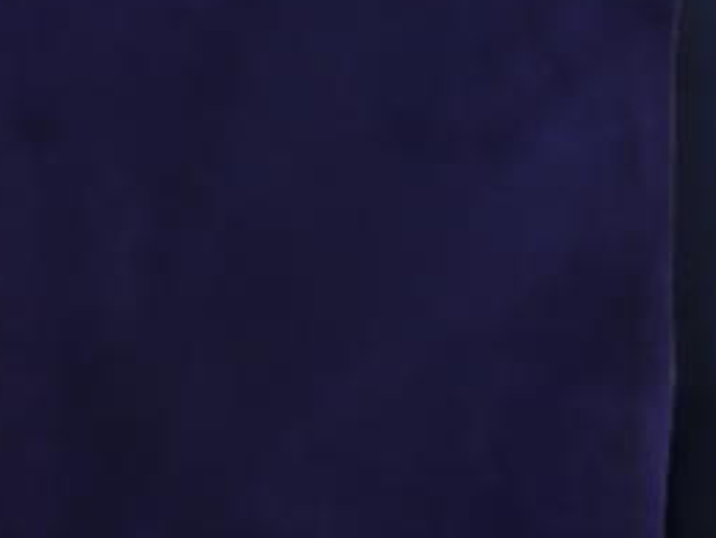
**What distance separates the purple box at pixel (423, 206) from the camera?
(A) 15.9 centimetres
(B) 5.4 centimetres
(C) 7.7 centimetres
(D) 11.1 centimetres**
(C)

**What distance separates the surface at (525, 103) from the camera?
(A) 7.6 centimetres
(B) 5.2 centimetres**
(A)

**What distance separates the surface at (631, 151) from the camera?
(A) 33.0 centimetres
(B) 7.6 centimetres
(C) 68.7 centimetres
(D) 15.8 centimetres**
(B)

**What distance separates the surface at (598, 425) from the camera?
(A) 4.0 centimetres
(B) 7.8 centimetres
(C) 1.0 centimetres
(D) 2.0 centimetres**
(B)

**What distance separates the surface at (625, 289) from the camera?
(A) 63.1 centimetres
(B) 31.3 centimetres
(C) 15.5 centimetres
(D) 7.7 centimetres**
(D)

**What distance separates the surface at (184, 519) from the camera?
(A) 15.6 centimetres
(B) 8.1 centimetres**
(B)

